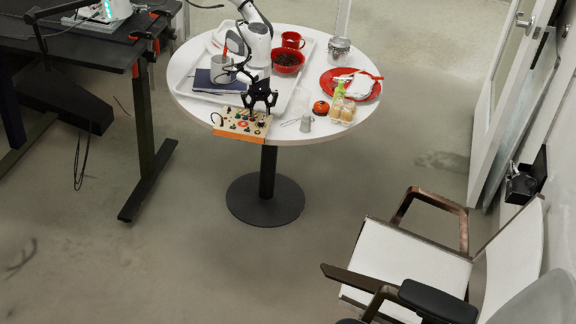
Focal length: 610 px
Judging from the image, how far is the eggs at (344, 114) from the red plate at (325, 81) in m? Digits only.
0.29

Judging from the image, how far is the folded napkin at (361, 91) from point (169, 81) in m? Digits only.
0.78

Judging from the image, how far is the wooden button board at (245, 124) from point (436, 283) in m? Digits only.
0.92

